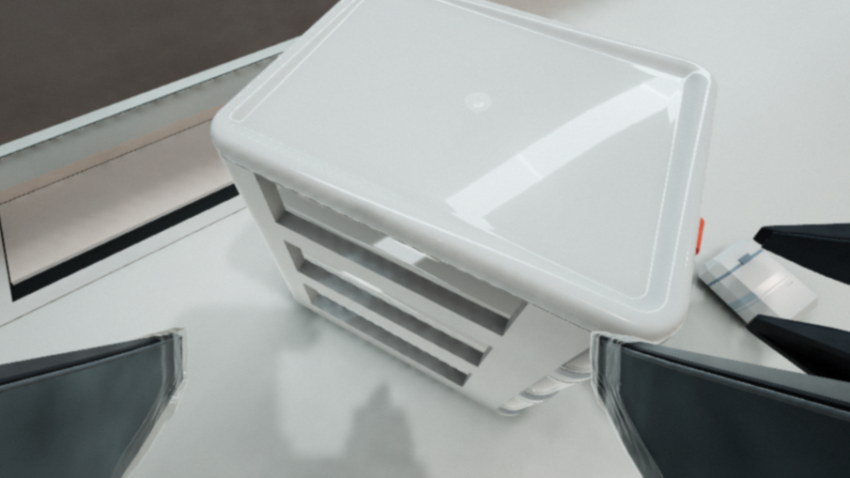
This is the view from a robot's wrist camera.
Estimate the small drawer cabinet's real width, not how big it looks in the image. Tell me briefly. Measured across, the small drawer cabinet comes to 0.161 meters.
I'd like to know the distance between the white earphone case located at (750, 270) and the small drawer cabinet located at (586, 176). Use a full sentence. The vector from the white earphone case located at (750, 270) to the small drawer cabinet located at (586, 176) has a length of 0.213 meters.
